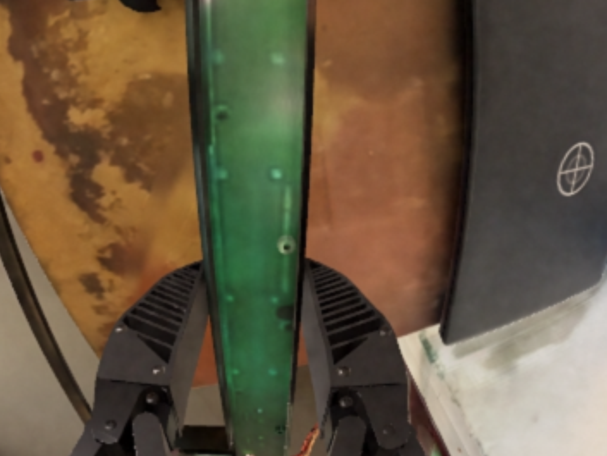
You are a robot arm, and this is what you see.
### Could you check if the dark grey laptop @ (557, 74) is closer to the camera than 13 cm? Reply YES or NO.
NO

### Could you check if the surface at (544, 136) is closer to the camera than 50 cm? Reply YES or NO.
YES

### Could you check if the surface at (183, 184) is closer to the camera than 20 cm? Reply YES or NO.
NO

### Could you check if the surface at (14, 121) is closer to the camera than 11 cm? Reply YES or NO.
NO

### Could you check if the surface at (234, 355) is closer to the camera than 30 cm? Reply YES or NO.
YES

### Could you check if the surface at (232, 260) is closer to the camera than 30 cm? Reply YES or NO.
YES

